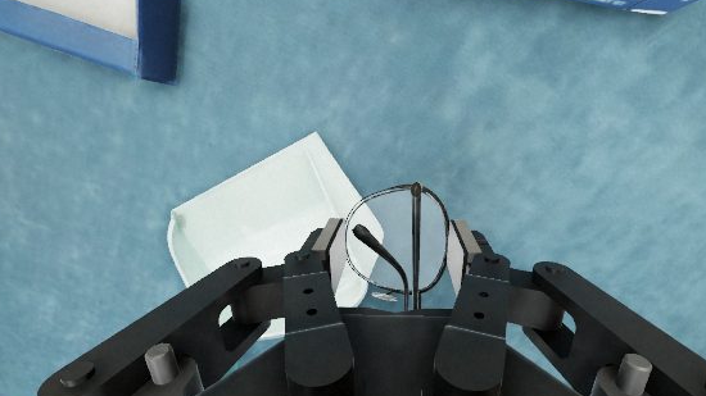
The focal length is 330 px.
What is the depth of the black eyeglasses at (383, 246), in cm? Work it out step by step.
Real span ≈ 4.9 cm
Edge pixels: (345, 246), (447, 246)
Apparent span = 447 - 345 = 102 px
Depth = focal length * real span / apparent span = 330 * 4.9 / 102 = 15.9 cm
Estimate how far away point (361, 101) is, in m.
0.23
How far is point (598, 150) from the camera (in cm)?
23.8
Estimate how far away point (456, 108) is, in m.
0.23
